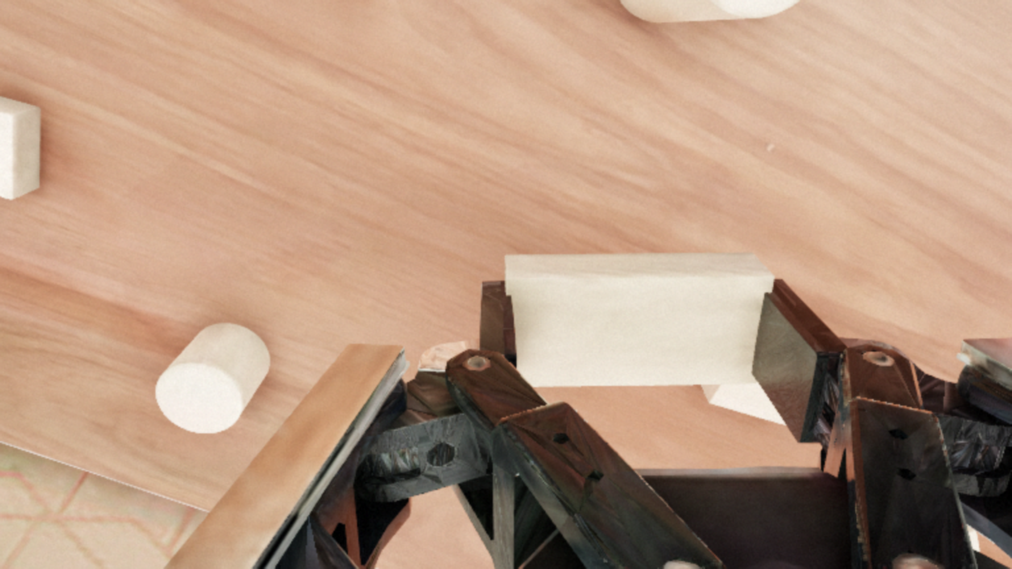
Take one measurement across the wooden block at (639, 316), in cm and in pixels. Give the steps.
Actual size ~ 3.2 cm
Edges: (639, 253), (640, 385)
Size in the image = sqrt((640 - 639)**2 + (385 - 253)**2) = 132 px
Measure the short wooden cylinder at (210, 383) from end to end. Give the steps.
Actual size ~ 4.0 cm
Edges: (175, 423), (255, 334)
Size in the image = sqrt((255 - 175)**2 + (423 - 334)**2) = 120 px
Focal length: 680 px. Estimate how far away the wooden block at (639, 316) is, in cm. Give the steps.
Distance = focal length * actual size / size in the image = 680 * 3.2 / 132 = 16.5 cm
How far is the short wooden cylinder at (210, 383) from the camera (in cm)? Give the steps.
Distance = focal length * actual size / size in the image = 680 * 4.0 / 120 = 22.7 cm
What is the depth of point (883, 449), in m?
0.092
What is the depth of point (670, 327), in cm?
15.7
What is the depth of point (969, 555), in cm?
7.5
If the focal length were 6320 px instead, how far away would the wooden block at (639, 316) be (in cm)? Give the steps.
Distance = focal length * actual size / size in the image = 6320 * 3.2 / 132 = 153.2 cm
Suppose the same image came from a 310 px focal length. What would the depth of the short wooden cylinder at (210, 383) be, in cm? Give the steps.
Distance = focal length * actual size / size in the image = 310 * 4.0 / 120 = 10.3 cm
